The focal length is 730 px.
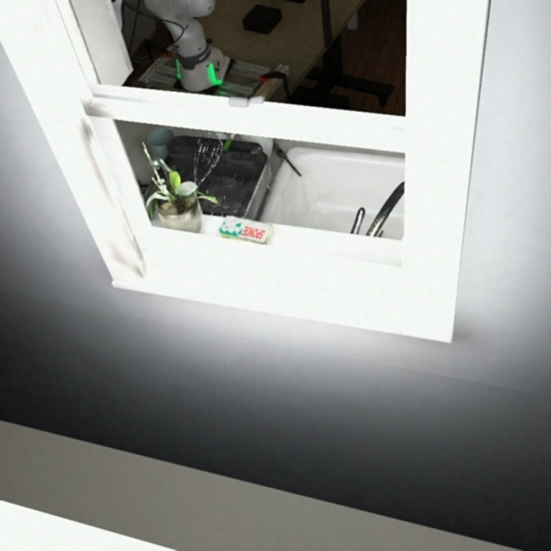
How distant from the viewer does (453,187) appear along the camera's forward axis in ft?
3.83

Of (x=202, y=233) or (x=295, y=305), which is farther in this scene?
(x=202, y=233)

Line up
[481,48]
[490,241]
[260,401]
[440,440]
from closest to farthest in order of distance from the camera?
[481,48], [490,241], [440,440], [260,401]

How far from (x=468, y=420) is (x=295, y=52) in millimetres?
1668

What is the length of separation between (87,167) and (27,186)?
0.834 feet

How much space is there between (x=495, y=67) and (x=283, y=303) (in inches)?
28.77

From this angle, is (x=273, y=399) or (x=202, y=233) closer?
(x=202, y=233)

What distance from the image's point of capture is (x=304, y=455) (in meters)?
2.27

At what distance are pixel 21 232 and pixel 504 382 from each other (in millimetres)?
1174

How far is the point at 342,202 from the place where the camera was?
237.4 cm

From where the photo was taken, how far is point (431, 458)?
2.03 m

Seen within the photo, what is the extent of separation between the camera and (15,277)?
1927mm

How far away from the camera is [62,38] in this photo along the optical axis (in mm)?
1275

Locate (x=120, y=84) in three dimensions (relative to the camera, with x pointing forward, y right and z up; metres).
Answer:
(1.844, -0.391, 0.483)

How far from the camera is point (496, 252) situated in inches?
52.01

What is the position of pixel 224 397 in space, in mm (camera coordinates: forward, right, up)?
(2119, -149, -355)

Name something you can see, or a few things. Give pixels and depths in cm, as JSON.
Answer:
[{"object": "faucet spout", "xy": [392, 196], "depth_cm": 192.0}, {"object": "potted orchid", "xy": [171, 201], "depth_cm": 171.0}]

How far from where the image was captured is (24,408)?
106.44 inches
